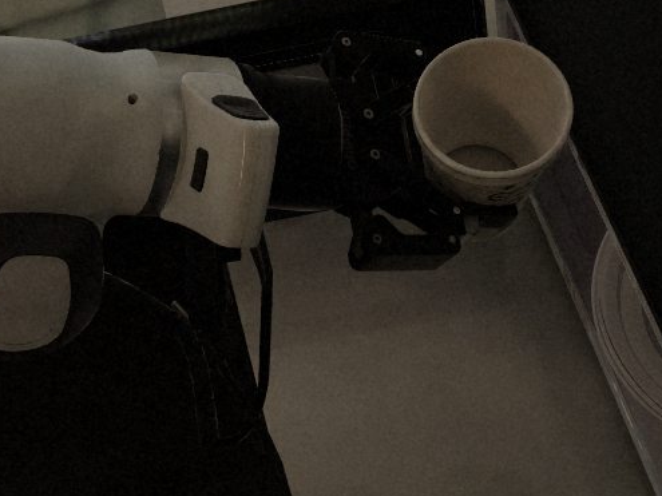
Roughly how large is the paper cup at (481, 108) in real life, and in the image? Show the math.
Actual size ≈ 8.8 cm
Edges: (413, 108), (573, 108)
Size in the image = 573 − 413 = 160 px
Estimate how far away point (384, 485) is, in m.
1.046
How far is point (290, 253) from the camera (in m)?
1.174
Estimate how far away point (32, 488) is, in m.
1.979
